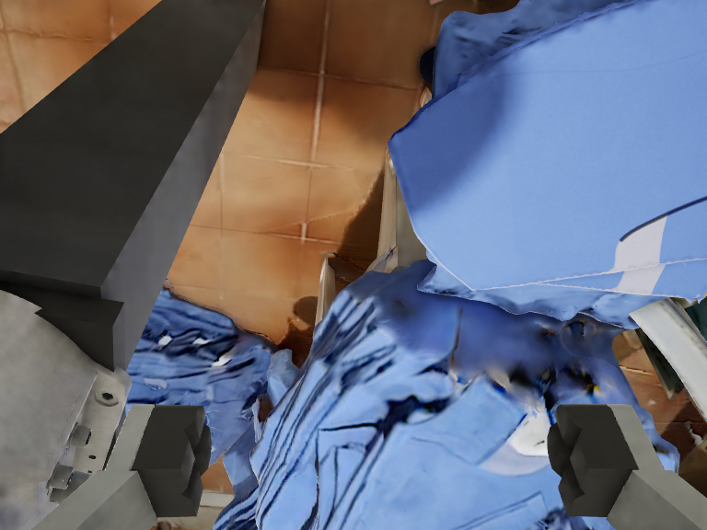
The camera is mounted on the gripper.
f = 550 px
Q1. So is the spot at x=703, y=250 further from the camera than 50 centimetres, would you say?
A1. Yes

Q2. Determine whether the spot at x=528, y=383 or the folded blue shirts seen at x=477, y=67 is closer to the camera. Tell me briefly.
A2. The folded blue shirts seen at x=477, y=67 are nearer.

Q3. Estimate the real-world distance between the folded blue shirts seen at x=477, y=67 and the spot at x=528, y=383. (in cm) Tell me briefly.
A3. Looks like 38.2 centimetres.

Q4. Figure out the depth difference between the spot at x=357, y=211 and the closer spot at x=645, y=512
(in cm) Tell me briefly.
A4. The spot at x=357, y=211 is farther by 121.2 centimetres.

Q5. Camera-wise, the spot at x=5, y=354 or the spot at x=237, y=247, which is closer? Tell me briefly.
A5. It looks like the spot at x=5, y=354 is nearer.

Q6. Work out how far the spot at x=5, y=354 is from the spot at x=645, y=512. (in cm) Tell me briefly.
A6. They're about 34.0 centimetres apart.

